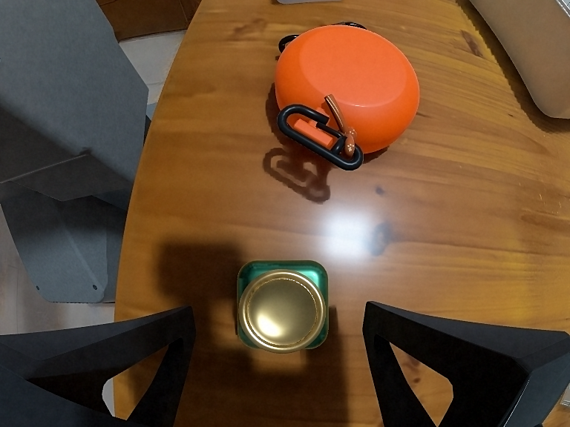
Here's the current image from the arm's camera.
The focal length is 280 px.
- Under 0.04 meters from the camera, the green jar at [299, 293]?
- No.
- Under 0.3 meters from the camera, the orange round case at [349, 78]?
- Yes.
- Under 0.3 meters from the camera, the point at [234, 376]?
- Yes.
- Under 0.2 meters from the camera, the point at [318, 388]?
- Yes.
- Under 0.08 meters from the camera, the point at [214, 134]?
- No.
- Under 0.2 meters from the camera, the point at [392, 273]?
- Yes.
